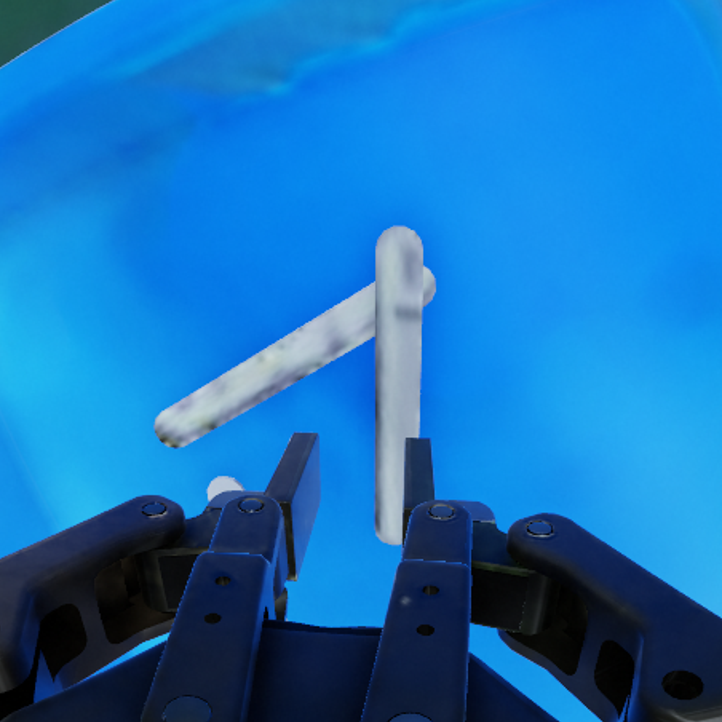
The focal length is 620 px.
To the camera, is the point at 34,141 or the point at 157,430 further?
the point at 157,430

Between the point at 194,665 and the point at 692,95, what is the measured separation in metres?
0.18

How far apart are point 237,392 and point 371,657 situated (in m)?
0.11

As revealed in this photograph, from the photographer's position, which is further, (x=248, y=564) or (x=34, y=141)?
(x=34, y=141)

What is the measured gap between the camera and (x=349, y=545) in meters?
0.20

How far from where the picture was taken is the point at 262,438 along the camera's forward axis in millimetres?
190

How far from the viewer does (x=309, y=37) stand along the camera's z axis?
0.464 feet

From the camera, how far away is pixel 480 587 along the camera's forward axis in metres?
0.11

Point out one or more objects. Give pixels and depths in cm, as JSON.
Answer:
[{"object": "grey strip", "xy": [396, 353], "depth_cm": 17.3}]

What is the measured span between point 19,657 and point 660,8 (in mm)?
209

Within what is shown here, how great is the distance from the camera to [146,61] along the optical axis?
0.13 metres

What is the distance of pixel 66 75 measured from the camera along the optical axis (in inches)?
5.02

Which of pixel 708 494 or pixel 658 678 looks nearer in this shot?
pixel 658 678

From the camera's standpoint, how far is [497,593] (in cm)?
10.9

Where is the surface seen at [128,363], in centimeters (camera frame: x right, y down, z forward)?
(-7.4, 0.2, 18.8)

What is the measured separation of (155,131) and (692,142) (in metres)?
0.16

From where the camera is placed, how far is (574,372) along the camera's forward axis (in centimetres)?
17.5

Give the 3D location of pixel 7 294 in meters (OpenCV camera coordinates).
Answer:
(-0.120, -0.020, 0.186)
